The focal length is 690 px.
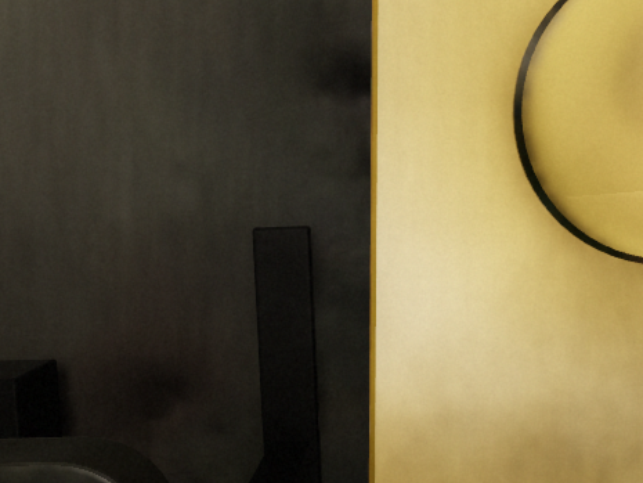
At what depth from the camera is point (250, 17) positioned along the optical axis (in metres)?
0.880

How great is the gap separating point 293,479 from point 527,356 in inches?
26.45

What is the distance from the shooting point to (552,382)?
145 mm

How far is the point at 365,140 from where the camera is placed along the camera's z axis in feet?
2.868

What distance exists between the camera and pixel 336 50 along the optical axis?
86.9 cm

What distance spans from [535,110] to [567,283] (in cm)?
4.0

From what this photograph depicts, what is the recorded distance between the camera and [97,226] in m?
0.928

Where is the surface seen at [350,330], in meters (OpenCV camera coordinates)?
(0.042, 0.115, 0.897)

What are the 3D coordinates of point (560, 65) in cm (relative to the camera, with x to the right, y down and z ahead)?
(4.0, -2.9, 11.1)

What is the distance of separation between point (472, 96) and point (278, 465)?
0.730m

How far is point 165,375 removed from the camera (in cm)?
93.4

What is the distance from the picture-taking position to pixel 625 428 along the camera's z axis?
14.4 centimetres

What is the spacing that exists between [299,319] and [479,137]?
738mm

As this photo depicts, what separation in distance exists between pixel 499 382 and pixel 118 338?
851 mm

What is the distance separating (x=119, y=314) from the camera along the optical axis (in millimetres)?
935

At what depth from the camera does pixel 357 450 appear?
2.985 ft

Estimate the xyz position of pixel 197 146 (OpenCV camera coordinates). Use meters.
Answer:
(-0.154, -0.122, 0.903)

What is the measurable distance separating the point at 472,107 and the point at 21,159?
0.894m
